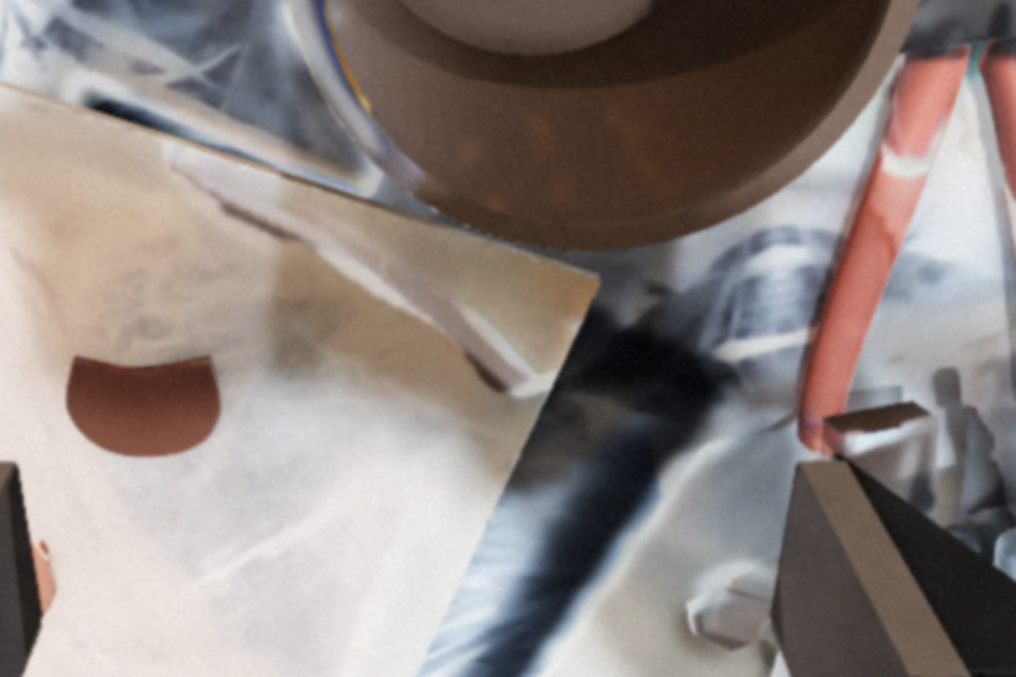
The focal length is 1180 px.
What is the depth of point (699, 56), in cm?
27.6
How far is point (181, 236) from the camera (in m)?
0.35
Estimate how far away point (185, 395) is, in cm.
36.5
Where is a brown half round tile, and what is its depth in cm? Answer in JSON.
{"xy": [157, 408], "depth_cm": 36.7}
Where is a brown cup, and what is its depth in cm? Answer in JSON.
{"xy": [421, 43], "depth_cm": 29.6}
